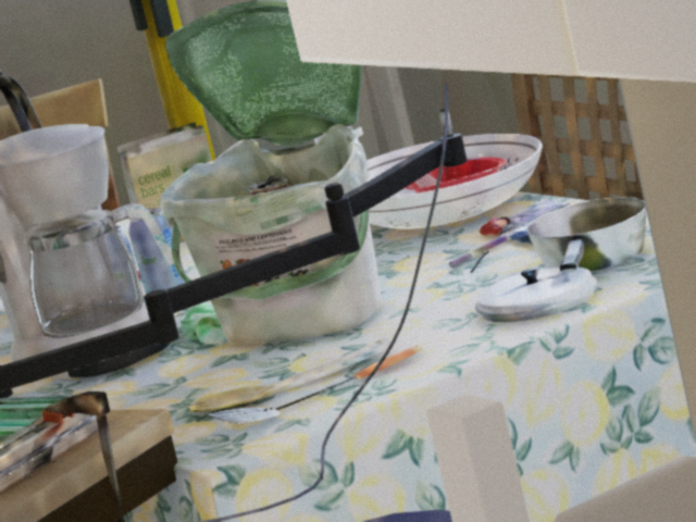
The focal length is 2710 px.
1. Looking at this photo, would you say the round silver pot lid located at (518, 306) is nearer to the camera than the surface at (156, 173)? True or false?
true
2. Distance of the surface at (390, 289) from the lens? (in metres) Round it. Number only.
3.7
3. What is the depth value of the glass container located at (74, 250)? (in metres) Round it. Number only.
3.6
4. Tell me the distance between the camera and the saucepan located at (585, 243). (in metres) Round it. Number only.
3.5
